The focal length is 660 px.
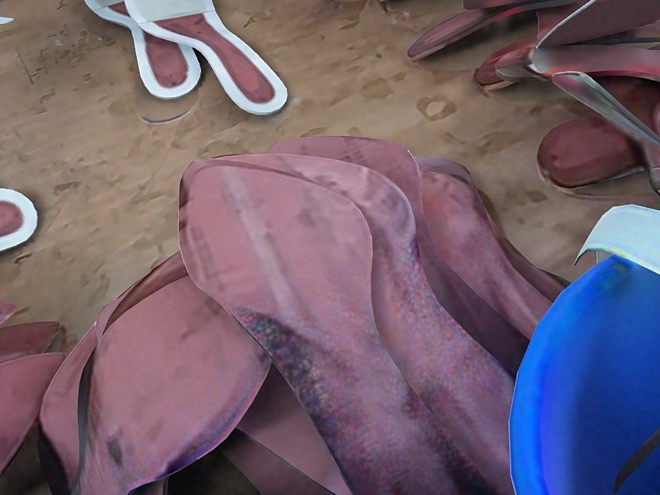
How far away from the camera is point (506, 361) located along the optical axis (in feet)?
1.14

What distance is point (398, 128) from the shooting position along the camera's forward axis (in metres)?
0.56

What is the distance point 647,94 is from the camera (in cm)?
49.5

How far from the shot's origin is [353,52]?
2.022 feet

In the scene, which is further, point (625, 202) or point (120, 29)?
point (120, 29)

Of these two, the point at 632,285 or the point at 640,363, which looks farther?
the point at 640,363

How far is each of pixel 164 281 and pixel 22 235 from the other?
26.0 centimetres

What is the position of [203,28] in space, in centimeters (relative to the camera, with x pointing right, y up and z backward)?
(-12.4, 21.5, -64.4)

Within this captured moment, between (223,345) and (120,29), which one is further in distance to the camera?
(120,29)

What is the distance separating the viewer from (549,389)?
0.27 meters

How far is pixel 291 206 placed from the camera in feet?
1.09

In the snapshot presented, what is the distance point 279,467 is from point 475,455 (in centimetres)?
13.1

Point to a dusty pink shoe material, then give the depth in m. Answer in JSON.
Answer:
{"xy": [401, 480], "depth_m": 0.298}

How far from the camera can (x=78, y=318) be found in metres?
0.50

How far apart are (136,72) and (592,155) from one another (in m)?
0.42

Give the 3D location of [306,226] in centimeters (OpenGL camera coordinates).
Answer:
(-1.2, 1.0, -31.8)

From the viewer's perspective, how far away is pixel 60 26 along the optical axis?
2.248 ft

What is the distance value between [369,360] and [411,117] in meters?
0.32
